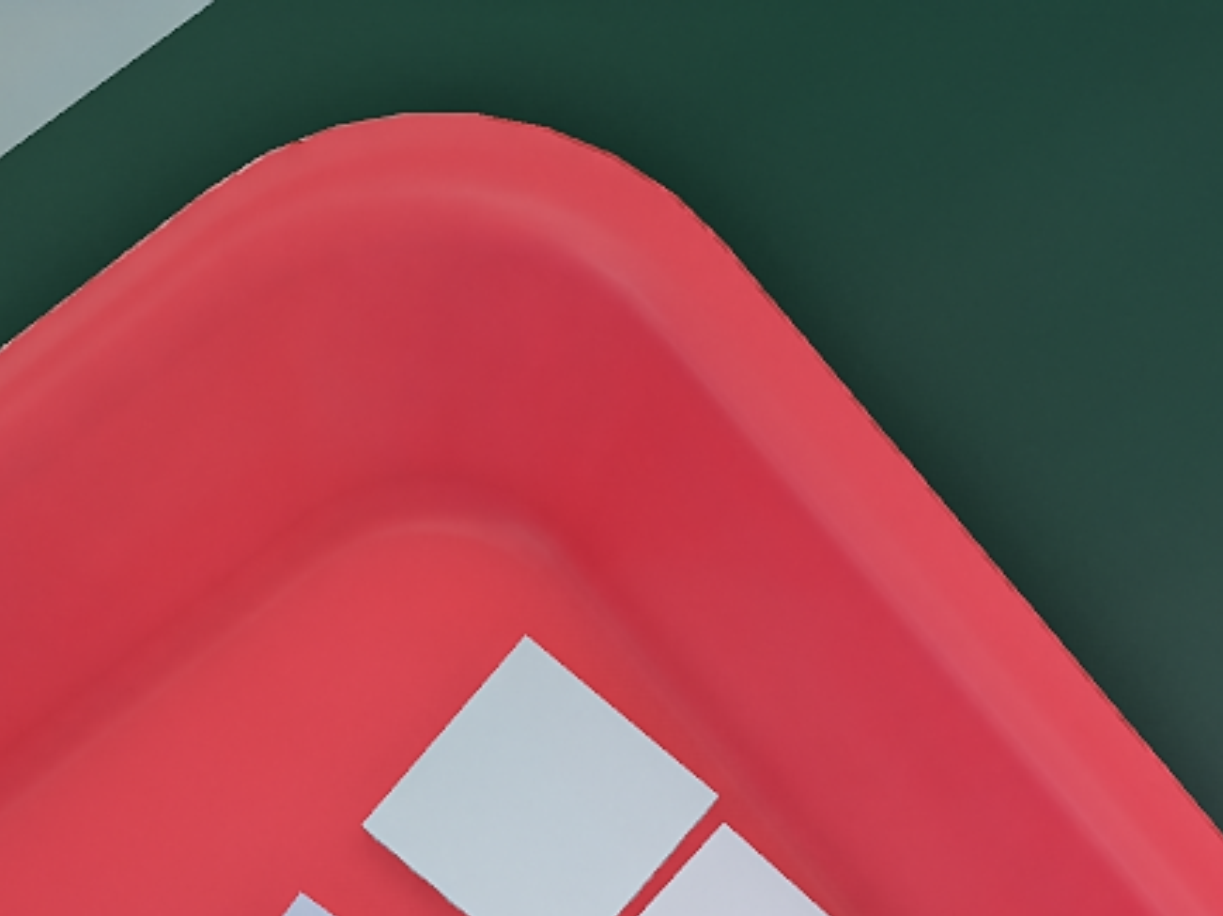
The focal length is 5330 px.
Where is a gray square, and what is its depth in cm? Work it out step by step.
Pixel: (525, 849)
Edge pixels: (443, 729), (636, 893)
Span in pixels = √((636 − 443)² + (893 − 729)²) = 253 px
Physical span ≈ 2.1 cm
Depth = focal length × physical span / span in pixels = 5330 × 2.1 / 253 = 44.2 cm
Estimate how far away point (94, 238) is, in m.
0.457
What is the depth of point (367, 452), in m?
0.445
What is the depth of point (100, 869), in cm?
44.3
